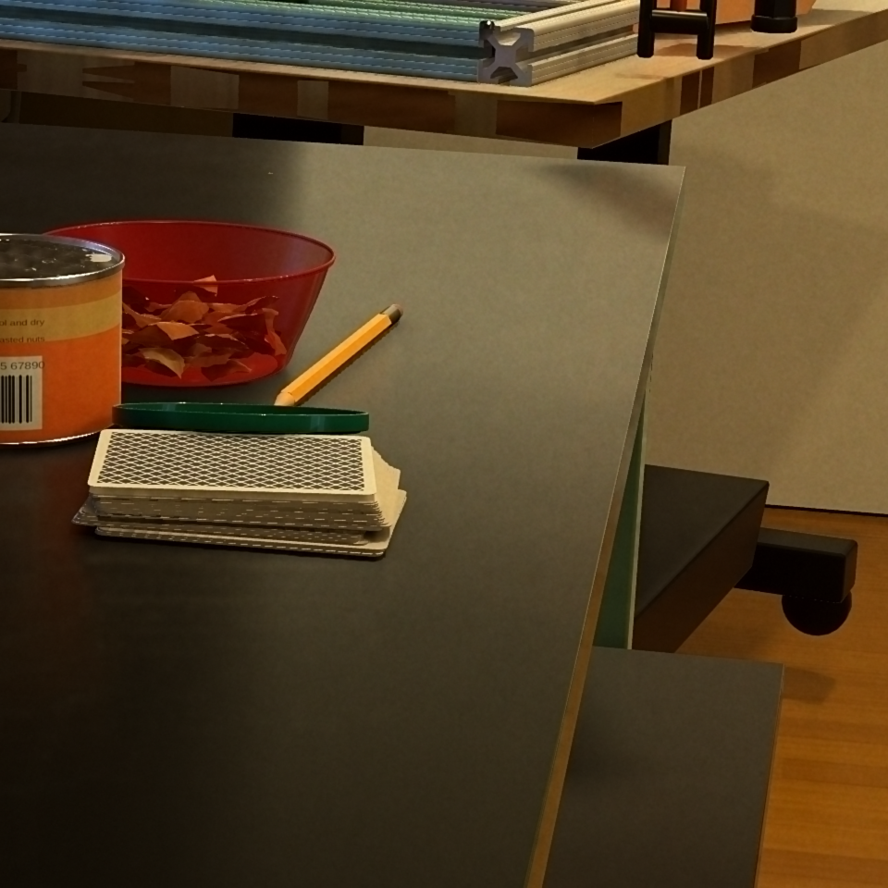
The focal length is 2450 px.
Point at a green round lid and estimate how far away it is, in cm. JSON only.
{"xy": [197, 418], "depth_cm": 82.5}
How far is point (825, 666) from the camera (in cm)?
280.0
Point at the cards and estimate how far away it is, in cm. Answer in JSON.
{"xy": [242, 455], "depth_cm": 80.2}
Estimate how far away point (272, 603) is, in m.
0.710
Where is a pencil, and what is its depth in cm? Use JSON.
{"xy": [386, 322], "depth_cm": 104.7}
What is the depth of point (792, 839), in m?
2.340
